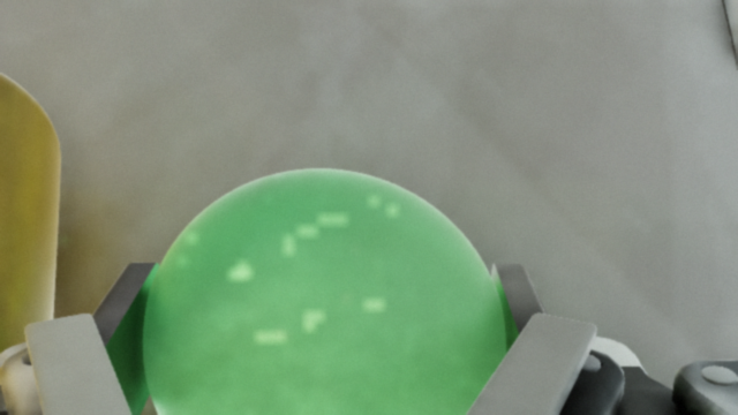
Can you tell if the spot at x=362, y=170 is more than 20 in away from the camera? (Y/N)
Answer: N
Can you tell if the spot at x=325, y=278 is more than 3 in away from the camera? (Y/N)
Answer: Y
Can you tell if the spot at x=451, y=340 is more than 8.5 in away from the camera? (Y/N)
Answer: N
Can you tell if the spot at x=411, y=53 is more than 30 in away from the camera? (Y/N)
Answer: N
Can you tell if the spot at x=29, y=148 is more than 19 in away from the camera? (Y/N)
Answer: N
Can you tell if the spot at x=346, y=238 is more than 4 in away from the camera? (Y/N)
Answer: Y
